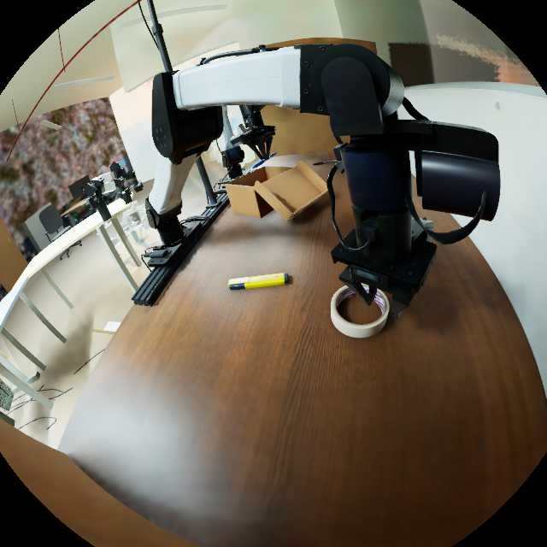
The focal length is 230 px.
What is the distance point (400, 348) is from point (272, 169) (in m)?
0.686

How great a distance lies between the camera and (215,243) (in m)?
0.585

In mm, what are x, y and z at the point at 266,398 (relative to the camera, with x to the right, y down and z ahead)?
(-9, 161, 260)

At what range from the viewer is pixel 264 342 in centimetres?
32.8

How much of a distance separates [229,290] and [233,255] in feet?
0.377

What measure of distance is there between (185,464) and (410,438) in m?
0.276

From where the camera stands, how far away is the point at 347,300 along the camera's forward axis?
358 mm

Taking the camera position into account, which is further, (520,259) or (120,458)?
(520,259)

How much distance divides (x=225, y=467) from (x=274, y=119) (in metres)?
1.527

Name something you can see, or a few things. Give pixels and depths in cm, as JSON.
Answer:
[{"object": "brown cardboard box", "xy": [307, 187], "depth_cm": 65.2}, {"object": "cream tape roll", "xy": [372, 328], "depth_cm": 28.5}, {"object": "yellow highlighter", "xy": [264, 282], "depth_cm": 41.2}]

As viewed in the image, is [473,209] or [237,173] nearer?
[473,209]

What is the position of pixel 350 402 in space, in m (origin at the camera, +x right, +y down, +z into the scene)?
(0.095, 0.158, 0.234)

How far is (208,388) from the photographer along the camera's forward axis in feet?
0.924

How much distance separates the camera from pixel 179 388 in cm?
28.5

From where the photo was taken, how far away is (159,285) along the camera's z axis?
46.0 cm

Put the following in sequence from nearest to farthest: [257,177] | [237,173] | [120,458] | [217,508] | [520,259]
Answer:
[217,508] < [120,458] < [520,259] < [257,177] < [237,173]

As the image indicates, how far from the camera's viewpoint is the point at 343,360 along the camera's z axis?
0.281 meters

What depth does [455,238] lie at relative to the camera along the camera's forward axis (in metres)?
0.108
